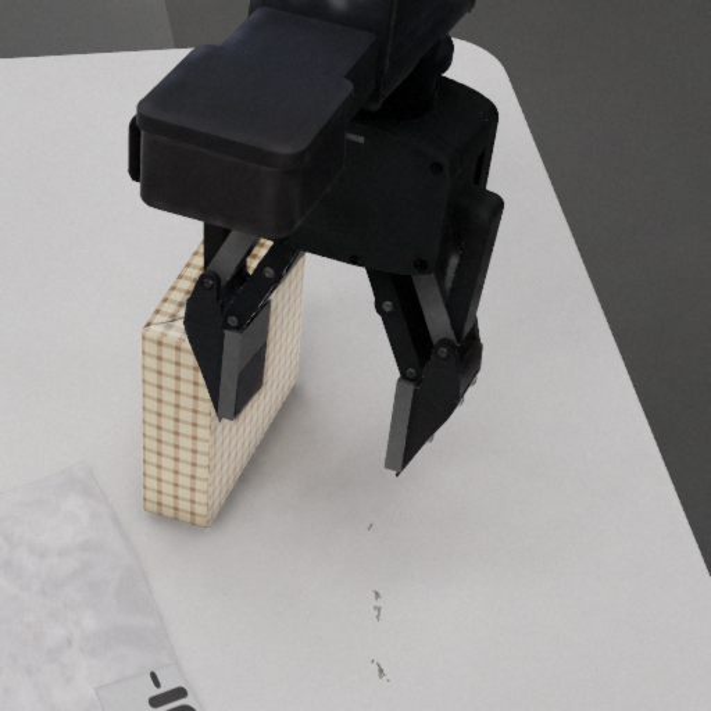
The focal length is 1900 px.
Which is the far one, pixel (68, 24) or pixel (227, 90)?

pixel (68, 24)

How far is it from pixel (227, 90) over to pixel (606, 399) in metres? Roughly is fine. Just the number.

0.4

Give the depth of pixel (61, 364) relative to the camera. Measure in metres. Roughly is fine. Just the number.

0.9

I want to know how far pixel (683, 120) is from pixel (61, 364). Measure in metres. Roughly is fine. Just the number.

1.6

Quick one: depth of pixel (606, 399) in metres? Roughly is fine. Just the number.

0.9

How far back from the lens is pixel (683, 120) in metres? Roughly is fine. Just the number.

2.4

